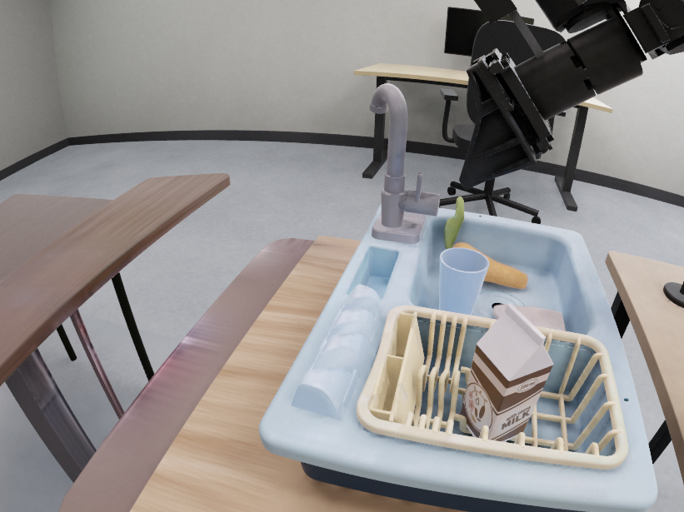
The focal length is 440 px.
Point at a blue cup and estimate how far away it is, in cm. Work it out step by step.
Position in the image: (455, 290)
Edges: (440, 277), (482, 284)
Span in the image = √((482 − 440)² + (284 − 277)²) = 43 px
Real span ≈ 4.1 cm
Distance from the camera = focal length × real span ÷ span in the image = 440 × 4.1 ÷ 43 = 42.0 cm
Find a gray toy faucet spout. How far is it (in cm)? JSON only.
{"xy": [396, 98], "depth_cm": 39.9}
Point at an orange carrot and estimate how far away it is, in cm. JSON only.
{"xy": [509, 278], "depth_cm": 49.6}
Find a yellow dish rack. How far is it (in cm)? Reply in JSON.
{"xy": [379, 405], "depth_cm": 30.6}
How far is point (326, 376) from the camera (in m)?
0.278
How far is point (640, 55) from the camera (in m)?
0.274
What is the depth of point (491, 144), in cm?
36.9
